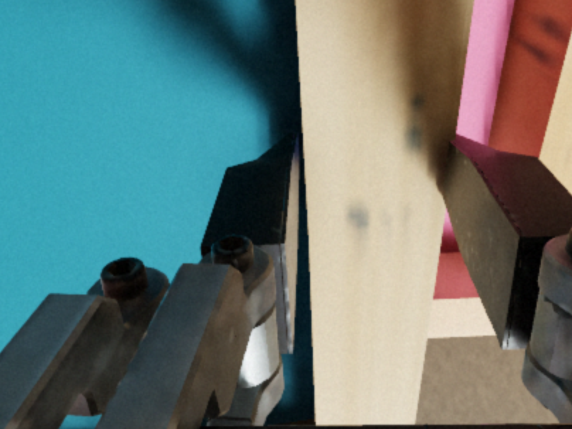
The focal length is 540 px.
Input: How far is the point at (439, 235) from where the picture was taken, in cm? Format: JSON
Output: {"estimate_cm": 12.7}
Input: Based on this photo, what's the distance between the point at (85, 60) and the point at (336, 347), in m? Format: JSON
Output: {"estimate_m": 0.096}
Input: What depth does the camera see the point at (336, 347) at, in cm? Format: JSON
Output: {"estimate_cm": 14.8}
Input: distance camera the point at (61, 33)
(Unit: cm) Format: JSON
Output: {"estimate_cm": 11.7}
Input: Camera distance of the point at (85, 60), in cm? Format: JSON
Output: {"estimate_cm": 12.2}
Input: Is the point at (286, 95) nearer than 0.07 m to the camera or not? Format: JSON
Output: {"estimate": false}
